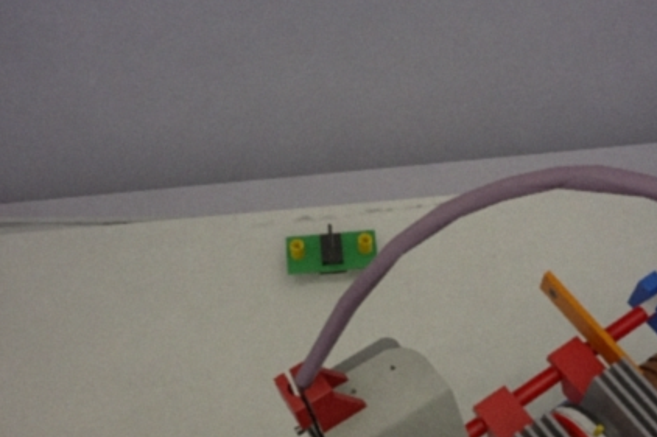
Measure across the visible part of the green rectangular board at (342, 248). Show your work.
Real size ≈ 8.3 cm
Endpoints: (286, 251), (376, 247)
Size in the image = √((376 − 286)² + (251 − 247)²) = 90 px
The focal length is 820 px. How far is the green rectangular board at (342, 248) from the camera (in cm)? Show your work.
Depth = focal length × real size / size in the image = 820 × 8.3 / 90 = 75.6 cm
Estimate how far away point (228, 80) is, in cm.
75.5
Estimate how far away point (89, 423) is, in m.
0.701
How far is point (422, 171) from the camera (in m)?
0.896
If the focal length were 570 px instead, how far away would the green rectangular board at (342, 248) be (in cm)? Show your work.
Depth = focal length × real size / size in the image = 570 × 8.3 / 90 = 52.6 cm
